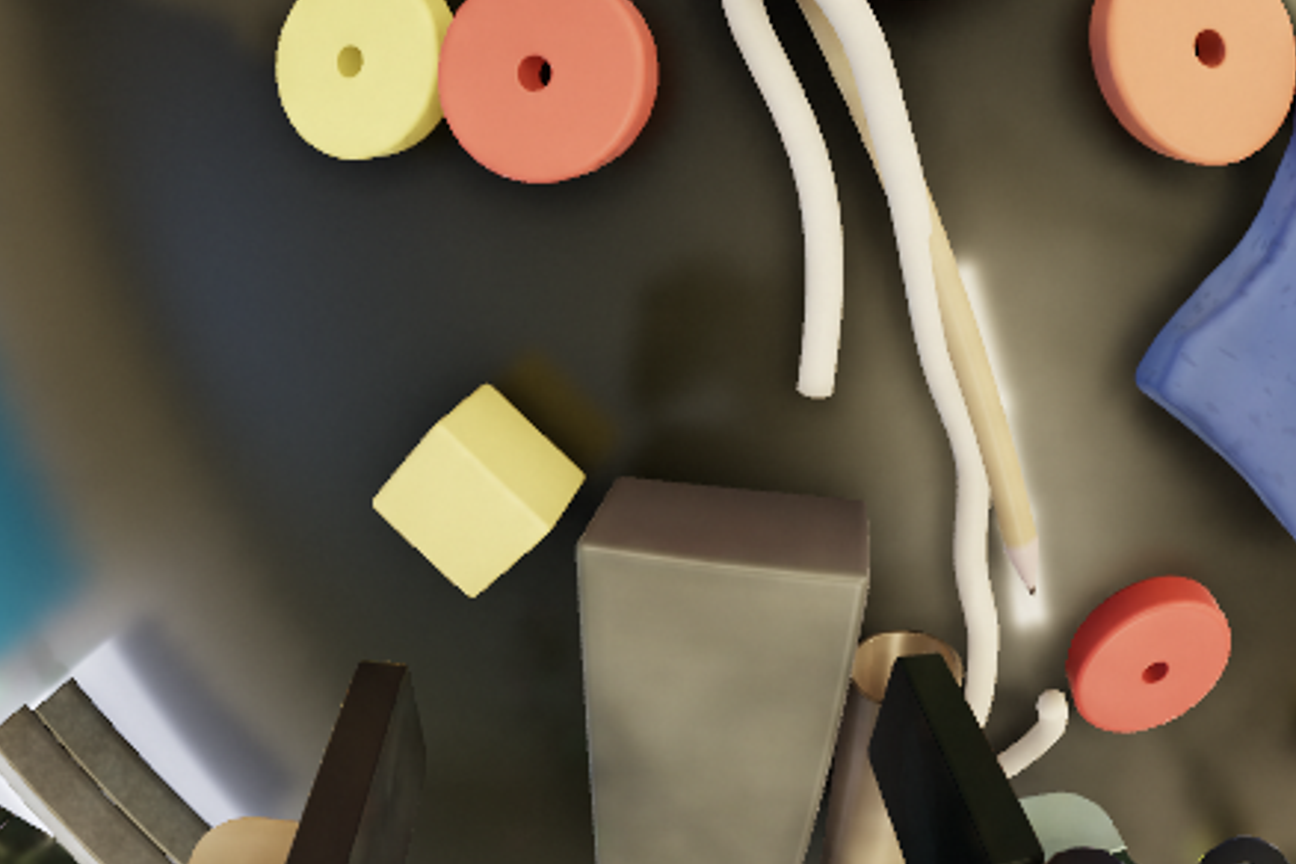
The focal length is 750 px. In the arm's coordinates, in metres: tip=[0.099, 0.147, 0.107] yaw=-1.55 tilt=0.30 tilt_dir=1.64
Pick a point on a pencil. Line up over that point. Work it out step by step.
Pencil: pixel (989, 430)
Spot straight below the gripper: (683, 599)
Error right in the picture ≈ 0.049 m
Error up in the picture ≈ 0.029 m
Picture right, in the arm's axes = (cos(yaw), sin(yaw)) = (cos(-1.55), sin(-1.55)) = (0.021, -1.000)
Picture up, in the arm's axes = (-sin(yaw), cos(yaw)) = (1.000, 0.021)
Move = error right × picture right + error up × picture up = 0.049 × (0.021, -1.000) + 0.029 × (1.000, 0.021) = (0.030, -0.048) m
Goal = tip + move = (0.099, 0.147) + (0.030, -0.048) = (0.129, 0.099) m
Length of the move = √(0.030² + (-0.048)²) = 0.057 m
Lined up before moving (within 0.02 m)? 0.057 ≥ 0.02, so no
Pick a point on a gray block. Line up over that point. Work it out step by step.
Gray block: pixel (726, 803)
Spot straight below the gripper: (683, 599)
Error right in the picture ≈ 0.014 m
Error up in the picture ≈ -0.054 m
Picture right, in the arm's axes = (cos(yaw), sin(yaw)) = (cos(-1.55), sin(-1.55)) = (0.021, -1.000)
Picture up, in the arm's axes = (-sin(yaw), cos(yaw)) = (1.000, 0.021)
Move = error right × picture right + error up × picture up = 0.014 × (0.021, -1.000) + (-0.054) × (1.000, 0.021) = (-0.054, -0.015) m
Goal = tip + move = (0.099, 0.147) + (-0.054, -0.015) = (0.045, 0.132) m
Length of the move = √((-0.054)² + (-0.015)²) = 0.056 m
Lined up before moving (within 0.02 m)? 0.056 ≥ 0.02, so no
